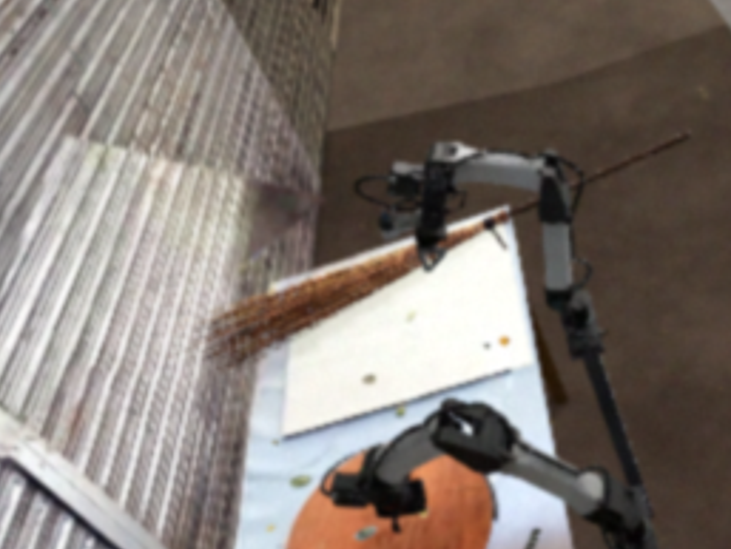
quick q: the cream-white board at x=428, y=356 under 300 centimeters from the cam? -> yes
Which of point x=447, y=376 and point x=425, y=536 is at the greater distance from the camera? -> point x=447, y=376
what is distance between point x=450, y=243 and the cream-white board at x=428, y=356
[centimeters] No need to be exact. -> 40
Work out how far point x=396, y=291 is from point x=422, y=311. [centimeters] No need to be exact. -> 14
